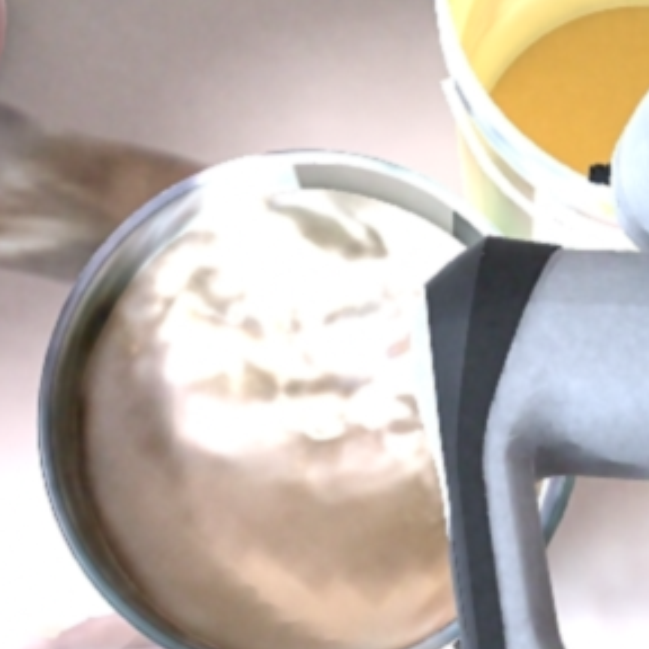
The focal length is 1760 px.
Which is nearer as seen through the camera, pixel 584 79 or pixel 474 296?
pixel 474 296

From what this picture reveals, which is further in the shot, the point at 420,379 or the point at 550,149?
the point at 550,149

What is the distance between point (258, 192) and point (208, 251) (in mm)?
48

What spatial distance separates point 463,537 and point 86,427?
1.471 ft

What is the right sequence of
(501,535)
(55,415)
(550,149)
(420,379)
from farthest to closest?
1. (550,149)
2. (55,415)
3. (420,379)
4. (501,535)

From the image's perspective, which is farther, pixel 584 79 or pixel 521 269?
pixel 584 79

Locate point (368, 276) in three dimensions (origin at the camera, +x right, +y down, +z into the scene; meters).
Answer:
(0.027, -0.029, 1.072)

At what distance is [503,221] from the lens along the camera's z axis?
4.049ft

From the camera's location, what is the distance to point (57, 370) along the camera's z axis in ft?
3.406

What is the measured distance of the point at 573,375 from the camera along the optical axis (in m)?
0.704

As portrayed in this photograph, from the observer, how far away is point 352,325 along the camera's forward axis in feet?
3.503

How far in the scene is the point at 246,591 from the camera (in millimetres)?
1056

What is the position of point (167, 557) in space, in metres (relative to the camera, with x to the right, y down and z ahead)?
(-0.094, 0.140, 1.065)

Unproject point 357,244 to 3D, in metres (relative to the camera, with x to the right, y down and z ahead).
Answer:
(0.020, -0.049, 1.076)

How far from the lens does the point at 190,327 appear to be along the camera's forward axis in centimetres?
107.9

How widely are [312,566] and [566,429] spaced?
0.370 metres

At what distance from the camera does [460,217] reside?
1034mm

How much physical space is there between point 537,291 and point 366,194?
1.263 feet

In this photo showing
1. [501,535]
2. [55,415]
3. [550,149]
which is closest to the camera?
[501,535]

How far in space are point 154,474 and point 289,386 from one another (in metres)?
0.099

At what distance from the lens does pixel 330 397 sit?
106.2 cm

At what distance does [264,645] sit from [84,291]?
234 mm

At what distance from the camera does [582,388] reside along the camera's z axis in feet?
2.311
